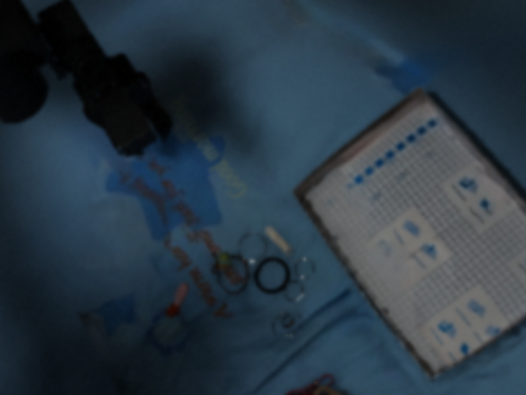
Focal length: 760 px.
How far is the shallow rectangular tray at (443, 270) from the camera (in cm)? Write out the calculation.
Actual span: about 36.0 cm
Edges: (354, 137), (510, 331)
Span in the image = sqrt((510 - 354)^2 + (331 - 137)^2) = 249 px
Depth = focal length * actual span / span in the image = 760 * 36.0 / 249 = 109.9 cm
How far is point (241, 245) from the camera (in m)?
1.170
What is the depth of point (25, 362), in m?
1.169
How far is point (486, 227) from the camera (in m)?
1.059
